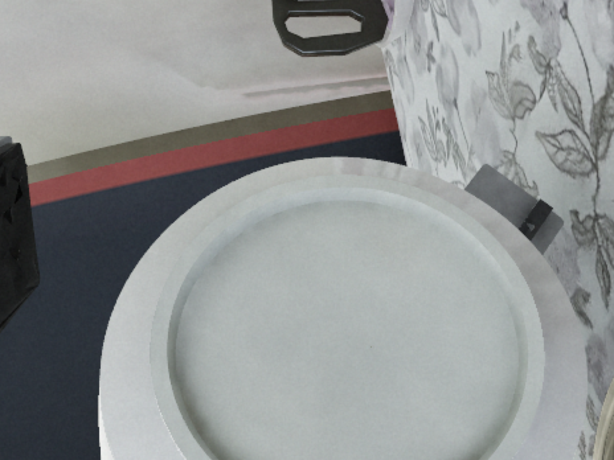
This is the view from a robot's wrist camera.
Query: How far does the camera sit from the small white bowl seen at column 301, row 323?
Result: 11.9 centimeters
Query: What's the camera's distance to the surface at column 388, row 282?
Result: 12.3 centimeters
Query: Could you figure out which of the surface at column 344, row 407 and the surface at column 592, row 345 is farther away?
Result: the surface at column 592, row 345
Query: Is the surface at column 384, row 245 nearer to the camera than the surface at column 442, row 147, or the other way round?
Result: the surface at column 384, row 245
Query: how far between the surface at column 388, row 282 and the small white bowl seen at column 301, row 323
Result: 1.8 centimeters
Query: What's the depth of the surface at column 573, row 417 in this frame?
Result: 11.3 centimeters
